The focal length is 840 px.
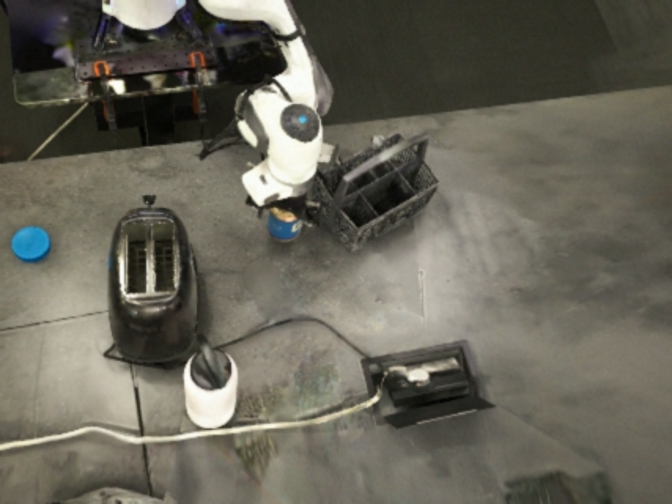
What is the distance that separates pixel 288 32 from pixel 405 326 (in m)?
0.643

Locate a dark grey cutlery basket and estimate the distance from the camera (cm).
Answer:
(402, 196), 179.2 cm

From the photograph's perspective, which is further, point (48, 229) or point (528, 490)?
point (48, 229)

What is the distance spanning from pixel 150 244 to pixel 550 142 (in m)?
0.987

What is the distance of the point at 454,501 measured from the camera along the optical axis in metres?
1.573

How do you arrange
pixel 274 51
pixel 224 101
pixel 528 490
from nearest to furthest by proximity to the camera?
1. pixel 528 490
2. pixel 274 51
3. pixel 224 101

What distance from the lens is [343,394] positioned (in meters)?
1.635

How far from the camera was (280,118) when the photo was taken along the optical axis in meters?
1.382

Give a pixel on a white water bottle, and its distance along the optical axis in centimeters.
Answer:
(216, 400), 140.5 centimeters

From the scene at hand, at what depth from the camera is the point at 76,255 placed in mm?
1687

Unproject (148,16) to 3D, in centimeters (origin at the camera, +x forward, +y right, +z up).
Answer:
(185.8, -41.6, 52.3)

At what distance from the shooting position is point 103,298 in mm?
1655

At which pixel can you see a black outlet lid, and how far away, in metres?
(411, 419), 1.578 metres

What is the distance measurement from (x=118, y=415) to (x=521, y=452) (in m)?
0.777

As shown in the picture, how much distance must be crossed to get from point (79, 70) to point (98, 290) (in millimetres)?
533

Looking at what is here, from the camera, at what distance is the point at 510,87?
3.270 m

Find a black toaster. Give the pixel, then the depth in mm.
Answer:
(139, 322), 1478 mm

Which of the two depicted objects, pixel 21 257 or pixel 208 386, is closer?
pixel 208 386

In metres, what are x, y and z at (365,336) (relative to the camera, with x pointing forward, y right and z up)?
(1.695, 0.061, -0.171)

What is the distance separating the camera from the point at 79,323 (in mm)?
1632

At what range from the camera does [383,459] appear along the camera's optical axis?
1590 millimetres
